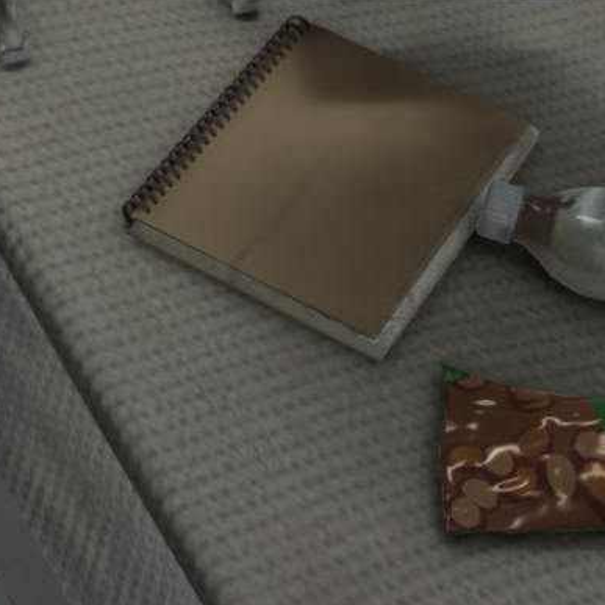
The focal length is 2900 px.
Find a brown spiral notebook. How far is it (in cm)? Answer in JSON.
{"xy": [296, 161], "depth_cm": 153.2}
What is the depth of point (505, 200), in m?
1.518
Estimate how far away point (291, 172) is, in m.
1.525
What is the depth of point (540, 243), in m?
1.522
